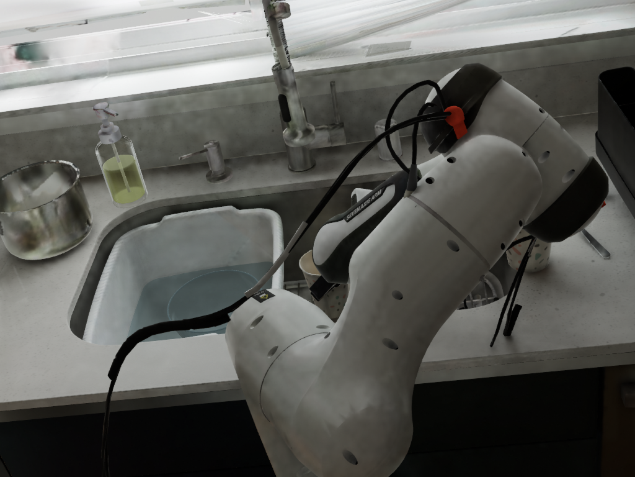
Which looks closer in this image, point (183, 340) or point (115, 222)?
point (183, 340)

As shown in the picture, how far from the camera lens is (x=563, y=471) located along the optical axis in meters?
1.249

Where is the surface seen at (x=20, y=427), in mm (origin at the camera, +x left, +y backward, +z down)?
(435, -1231, 275)

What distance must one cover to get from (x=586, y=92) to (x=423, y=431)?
0.732 m

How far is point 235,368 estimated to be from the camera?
2.764 ft

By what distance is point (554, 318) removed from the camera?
113.3 cm

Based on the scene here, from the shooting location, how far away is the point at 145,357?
120.4cm

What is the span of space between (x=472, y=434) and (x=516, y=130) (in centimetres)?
53.3

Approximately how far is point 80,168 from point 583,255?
0.992 metres

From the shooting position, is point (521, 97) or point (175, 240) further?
point (175, 240)

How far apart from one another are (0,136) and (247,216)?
1.740 feet

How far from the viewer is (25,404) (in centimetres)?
117.5

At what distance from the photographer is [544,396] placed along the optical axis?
1.163 m

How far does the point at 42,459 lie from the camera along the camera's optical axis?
1271mm

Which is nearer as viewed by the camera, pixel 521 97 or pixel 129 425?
pixel 521 97

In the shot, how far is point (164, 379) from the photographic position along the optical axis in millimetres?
1160

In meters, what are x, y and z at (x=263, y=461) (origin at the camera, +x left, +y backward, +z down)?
(0.080, -1.258, 0.333)

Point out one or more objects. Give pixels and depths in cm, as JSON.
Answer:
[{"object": "soap dispenser bottle", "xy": [120, 159], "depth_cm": 150.4}, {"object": "flat grey rectangle", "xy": [374, 48], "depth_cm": 155.1}, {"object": "steel pot", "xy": [32, 221], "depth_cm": 140.4}]
